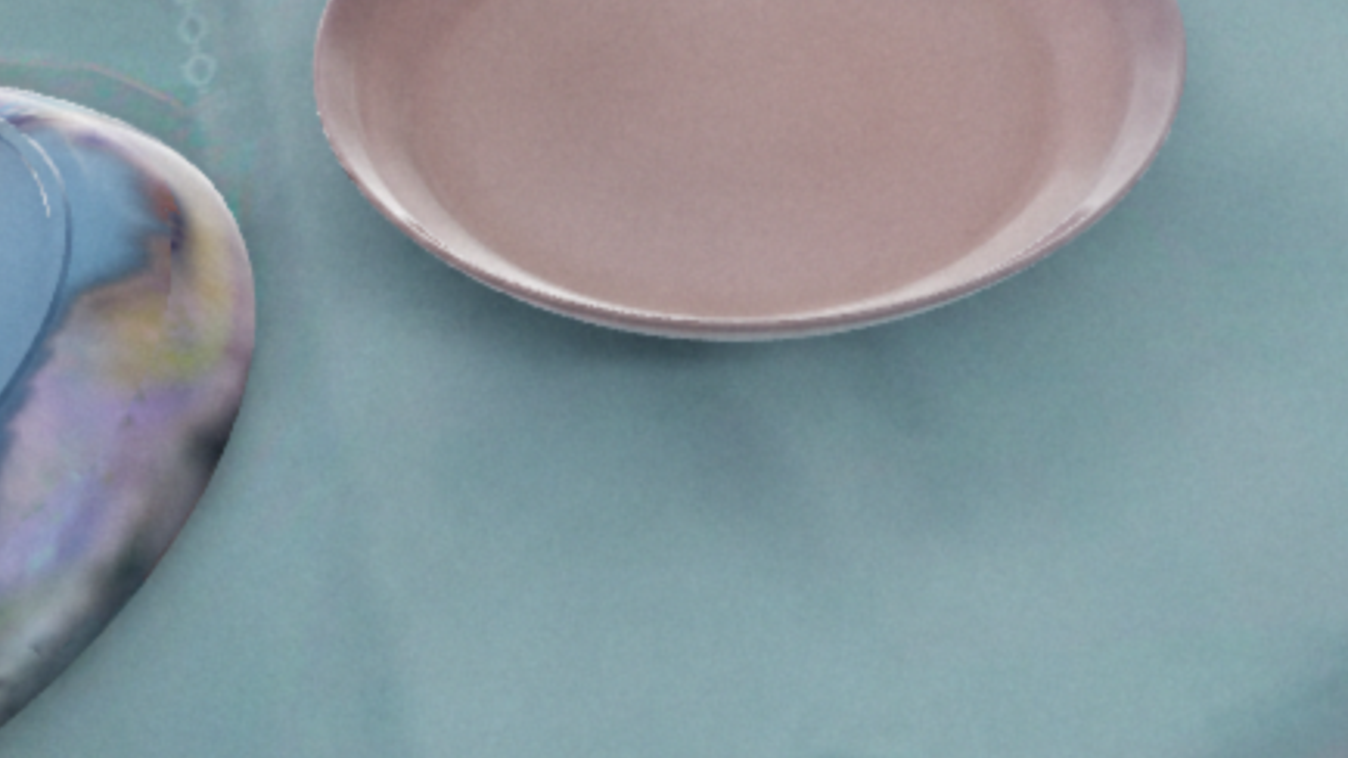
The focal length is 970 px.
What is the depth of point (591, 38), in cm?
33.1
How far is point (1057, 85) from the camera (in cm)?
29.5
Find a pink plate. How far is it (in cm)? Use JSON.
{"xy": [601, 69], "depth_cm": 32.1}
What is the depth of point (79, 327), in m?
0.235
